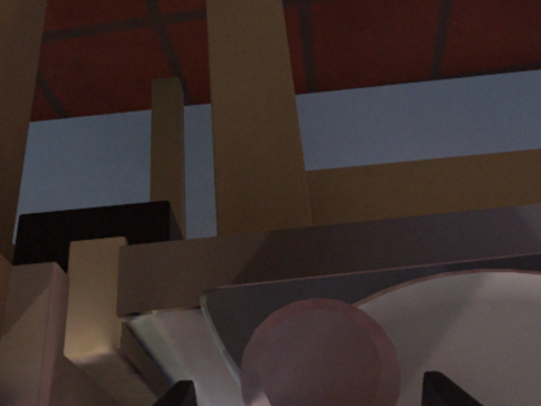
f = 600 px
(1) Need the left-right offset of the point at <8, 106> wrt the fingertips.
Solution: 6.4 in left
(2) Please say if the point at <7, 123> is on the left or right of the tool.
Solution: Left
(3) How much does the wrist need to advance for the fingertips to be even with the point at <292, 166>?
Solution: 8.7 in
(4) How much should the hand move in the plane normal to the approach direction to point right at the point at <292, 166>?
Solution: 0.1 in left and 1.4 in down
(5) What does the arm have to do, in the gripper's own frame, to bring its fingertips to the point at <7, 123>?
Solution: 6.4 in left, 0.6 in down and 9.5 in forward
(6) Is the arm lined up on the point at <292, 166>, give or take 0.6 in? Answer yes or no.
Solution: No
